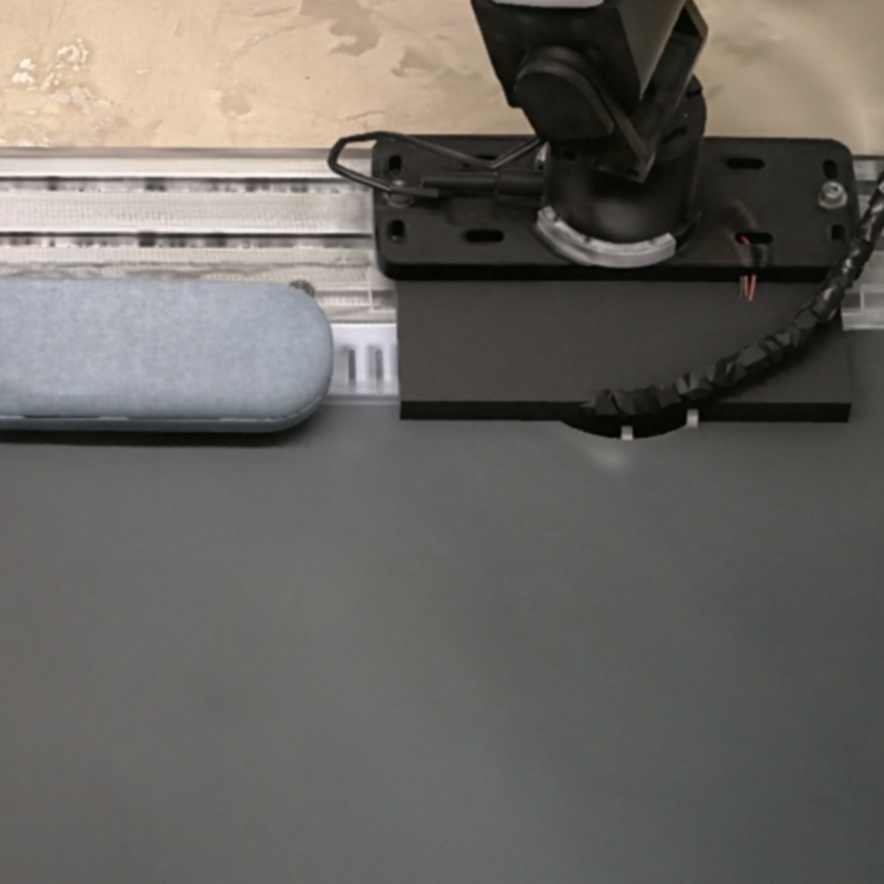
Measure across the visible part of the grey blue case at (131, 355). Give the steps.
Physical size ~ 6.4 cm
Edges: (131, 430), (133, 278)
Size in the image = sqrt((133 - 131)**2 + (430 - 278)**2) = 152 px
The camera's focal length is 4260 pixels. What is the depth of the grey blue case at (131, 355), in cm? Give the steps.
Distance from the camera = focal length * physical size / size in the image = 4260 * 6.4 / 152 = 179.4 cm
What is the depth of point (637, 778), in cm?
161.7
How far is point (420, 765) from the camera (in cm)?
161.9
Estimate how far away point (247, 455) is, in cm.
170.7
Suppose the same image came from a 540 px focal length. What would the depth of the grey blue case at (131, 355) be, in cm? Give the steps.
Distance from the camera = focal length * physical size / size in the image = 540 * 6.4 / 152 = 22.7 cm
